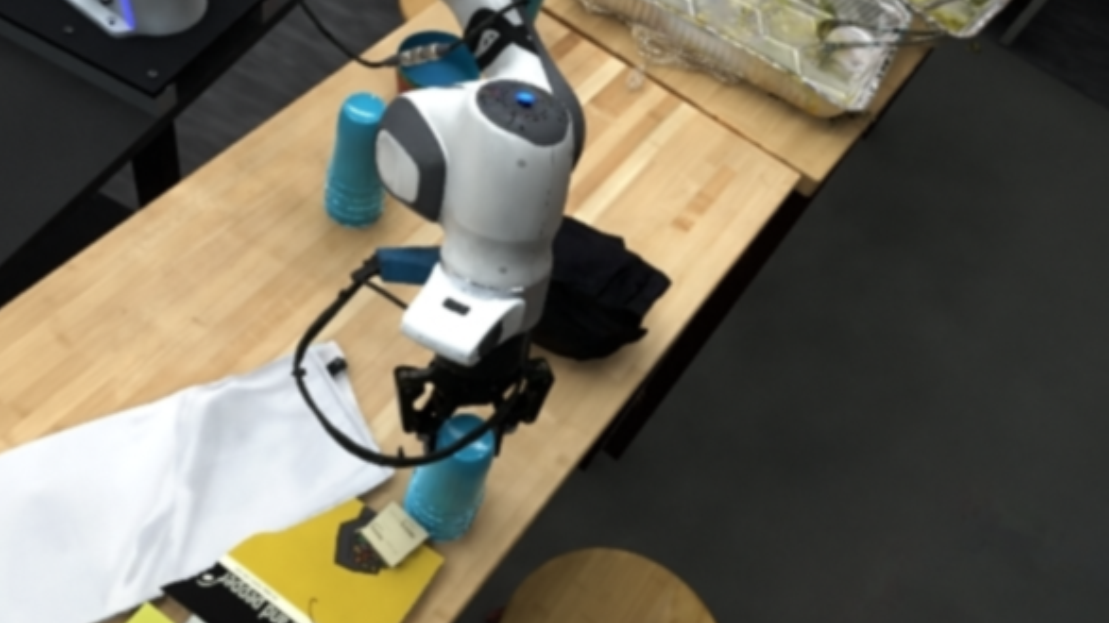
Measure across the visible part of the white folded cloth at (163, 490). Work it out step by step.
Physical size: about 18.8 cm
Endpoints: (126, 411), (202, 572)
Apparent size = sqrt((202 - 126)^2 + (572 - 411)^2) = 178 px
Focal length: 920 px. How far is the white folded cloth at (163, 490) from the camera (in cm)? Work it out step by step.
Depth = focal length * physical size / apparent size = 920 * 18.8 / 178 = 97.2 cm
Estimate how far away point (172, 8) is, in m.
1.27
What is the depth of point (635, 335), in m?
1.04
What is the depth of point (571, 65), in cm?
138.5
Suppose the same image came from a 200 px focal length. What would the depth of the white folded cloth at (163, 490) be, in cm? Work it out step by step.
Depth = focal length * physical size / apparent size = 200 * 18.8 / 178 = 21.1 cm
